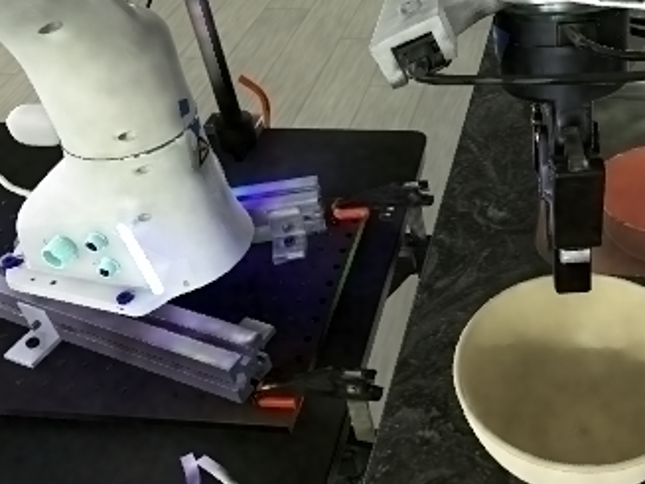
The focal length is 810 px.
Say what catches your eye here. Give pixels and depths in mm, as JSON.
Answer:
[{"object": "beige bowl", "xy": [630, 370], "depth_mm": 506}]

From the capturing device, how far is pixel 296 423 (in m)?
0.71

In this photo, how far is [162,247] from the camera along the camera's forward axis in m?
0.73

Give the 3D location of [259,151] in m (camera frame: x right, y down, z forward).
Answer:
(-0.073, -0.113, 1.046)

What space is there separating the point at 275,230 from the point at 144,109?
0.24 m

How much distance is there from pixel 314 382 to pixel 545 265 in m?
0.22

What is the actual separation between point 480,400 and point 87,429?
0.40 m

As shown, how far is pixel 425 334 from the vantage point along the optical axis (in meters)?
0.59

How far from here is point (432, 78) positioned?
13.86 inches

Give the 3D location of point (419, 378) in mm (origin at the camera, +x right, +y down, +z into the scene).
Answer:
(69, 95, 566)

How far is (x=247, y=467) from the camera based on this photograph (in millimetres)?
689

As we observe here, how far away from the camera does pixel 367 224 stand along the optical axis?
0.90 metres

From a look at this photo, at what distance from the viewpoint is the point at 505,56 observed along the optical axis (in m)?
0.43

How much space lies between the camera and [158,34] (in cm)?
65.6

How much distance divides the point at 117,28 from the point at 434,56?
312mm
